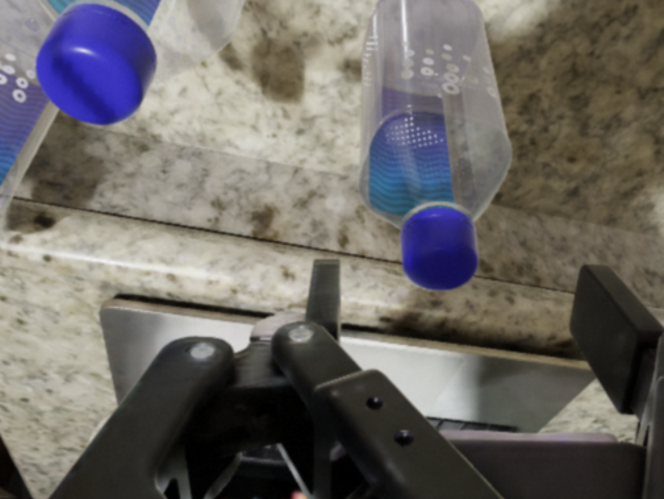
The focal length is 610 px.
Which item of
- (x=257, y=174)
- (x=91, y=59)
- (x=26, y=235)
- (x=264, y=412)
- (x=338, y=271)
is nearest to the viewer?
(x=264, y=412)

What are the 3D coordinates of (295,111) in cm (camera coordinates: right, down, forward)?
(-2.4, -9.1, 40.4)

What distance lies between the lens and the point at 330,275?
0.150m

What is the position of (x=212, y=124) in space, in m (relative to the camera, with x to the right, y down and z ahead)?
(-0.081, -0.085, 0.416)

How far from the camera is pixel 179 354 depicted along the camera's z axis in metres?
0.113

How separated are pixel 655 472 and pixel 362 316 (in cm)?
29.4

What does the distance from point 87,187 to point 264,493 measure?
291 mm

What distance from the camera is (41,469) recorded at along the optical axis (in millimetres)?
596

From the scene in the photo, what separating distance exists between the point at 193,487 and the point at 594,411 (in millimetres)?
420

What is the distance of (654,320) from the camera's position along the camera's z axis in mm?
130

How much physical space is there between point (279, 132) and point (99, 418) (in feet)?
0.914

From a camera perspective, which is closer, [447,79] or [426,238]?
[426,238]

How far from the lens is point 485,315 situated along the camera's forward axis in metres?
0.379

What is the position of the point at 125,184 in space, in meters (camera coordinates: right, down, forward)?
(-0.132, -0.041, 0.396)

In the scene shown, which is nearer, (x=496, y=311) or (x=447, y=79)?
(x=447, y=79)

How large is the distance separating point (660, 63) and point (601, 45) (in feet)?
0.135

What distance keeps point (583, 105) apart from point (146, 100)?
0.284 meters

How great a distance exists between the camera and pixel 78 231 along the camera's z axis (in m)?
0.354

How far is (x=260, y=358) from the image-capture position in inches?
4.79

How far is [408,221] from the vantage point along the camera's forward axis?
244mm

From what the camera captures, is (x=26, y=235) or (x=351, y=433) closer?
(x=351, y=433)

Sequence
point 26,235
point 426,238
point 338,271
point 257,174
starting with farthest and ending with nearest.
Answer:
point 257,174
point 26,235
point 426,238
point 338,271

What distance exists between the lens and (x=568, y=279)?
0.425 meters
